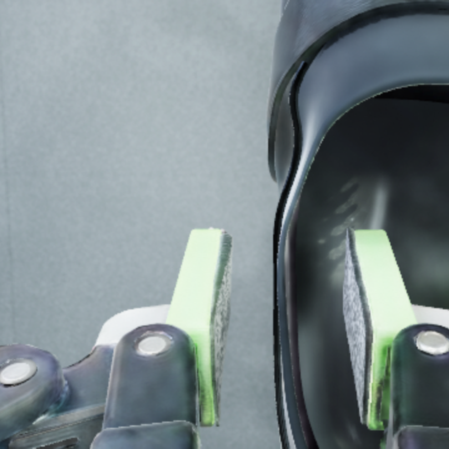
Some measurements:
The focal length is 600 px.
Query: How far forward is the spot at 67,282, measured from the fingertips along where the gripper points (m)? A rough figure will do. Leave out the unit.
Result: 0.08
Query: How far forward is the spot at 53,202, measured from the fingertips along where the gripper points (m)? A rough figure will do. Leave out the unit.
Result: 0.09
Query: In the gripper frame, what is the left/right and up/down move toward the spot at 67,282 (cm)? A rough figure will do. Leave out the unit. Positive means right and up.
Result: [-8, -5]
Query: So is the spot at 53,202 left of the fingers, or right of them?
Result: left
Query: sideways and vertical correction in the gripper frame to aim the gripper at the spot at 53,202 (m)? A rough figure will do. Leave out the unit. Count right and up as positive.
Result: [-0.09, -0.02]
